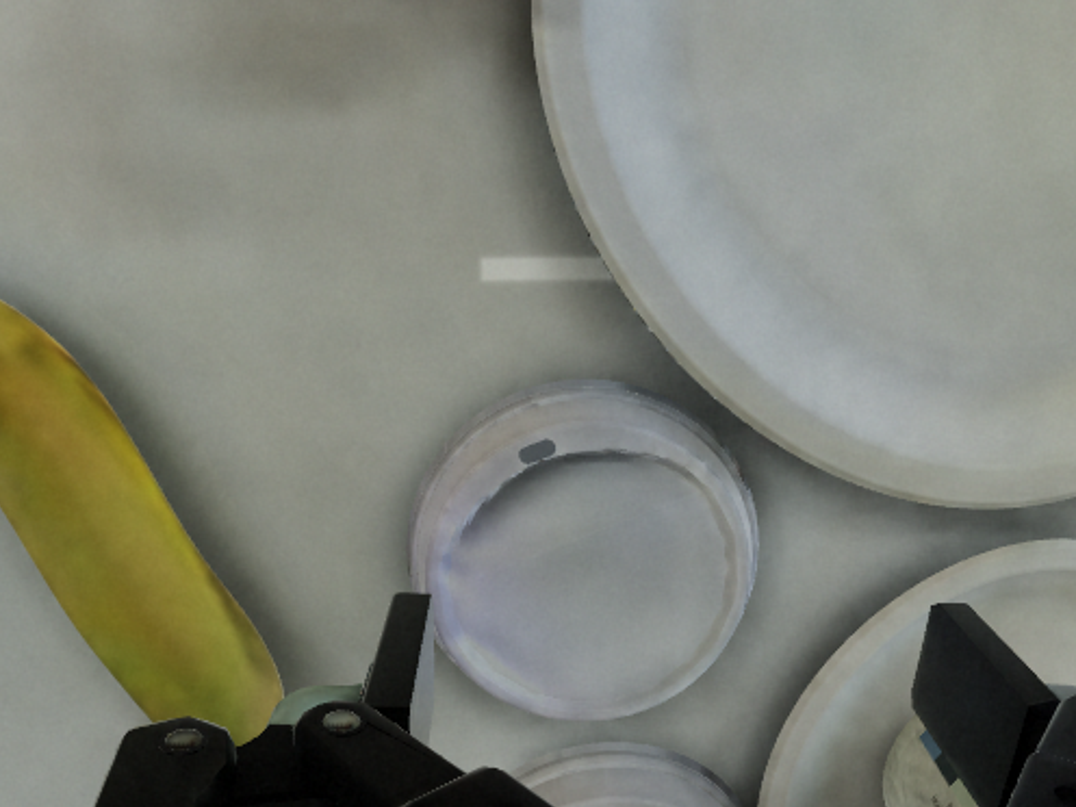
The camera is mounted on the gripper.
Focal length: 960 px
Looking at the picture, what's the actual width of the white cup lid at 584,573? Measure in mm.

83

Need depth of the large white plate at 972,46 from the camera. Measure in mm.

202

